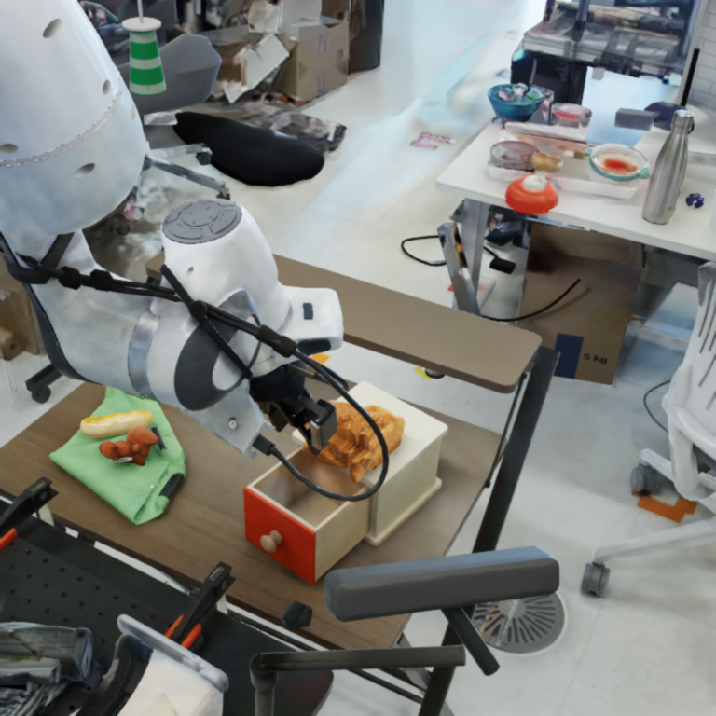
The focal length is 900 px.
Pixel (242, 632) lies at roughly 0.98 m from the camera.
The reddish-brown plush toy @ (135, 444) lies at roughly 1.23 m from the camera.
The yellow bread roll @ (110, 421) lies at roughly 1.29 m from the camera.
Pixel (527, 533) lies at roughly 2.13 m from the camera.
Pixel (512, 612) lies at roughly 1.95 m from the camera.
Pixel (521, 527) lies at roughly 2.15 m from the camera.
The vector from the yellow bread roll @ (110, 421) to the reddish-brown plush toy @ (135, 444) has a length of 0.08 m.
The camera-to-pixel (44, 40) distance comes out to 0.51 m.
